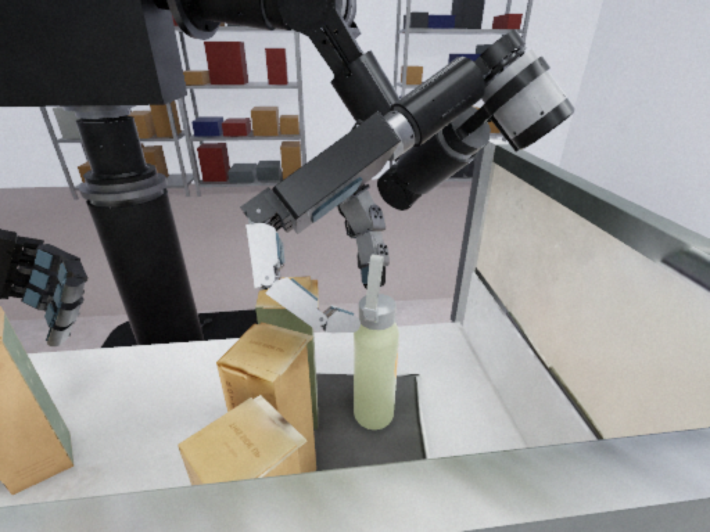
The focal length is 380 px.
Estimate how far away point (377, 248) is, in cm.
44.6
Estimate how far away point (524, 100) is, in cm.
39.1
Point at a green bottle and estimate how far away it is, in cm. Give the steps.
Pixel: (380, 398)
Edge pixels: (353, 376), (396, 376)
Size in the image = 396 - 353 = 43 px
Actual size ≈ 5.5 cm
Depth = focal length × actual size / size in the image = 380 × 5.5 / 43 = 48.6 cm
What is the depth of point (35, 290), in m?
0.557
